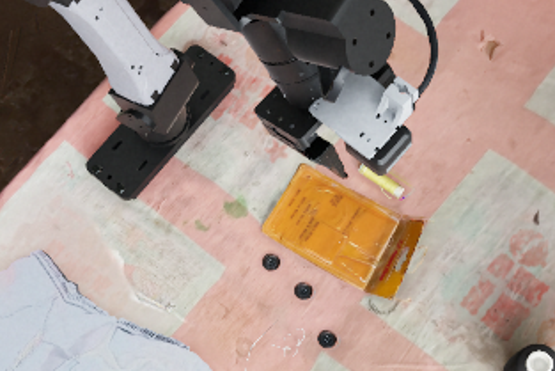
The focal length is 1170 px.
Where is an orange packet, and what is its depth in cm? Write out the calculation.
Pixel: (316, 229)
Edges: (280, 200), (409, 263)
Span in pixels = sqrt((409 - 280)**2 + (263 - 200)**2) = 144 px
Real span ~ 16.4 cm
Distance from the camera = focal length * real span / span in pixels = 1170 * 16.4 / 144 = 133.2 cm
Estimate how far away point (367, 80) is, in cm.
92.0
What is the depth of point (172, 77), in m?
1.22
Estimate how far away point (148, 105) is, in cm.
121.1
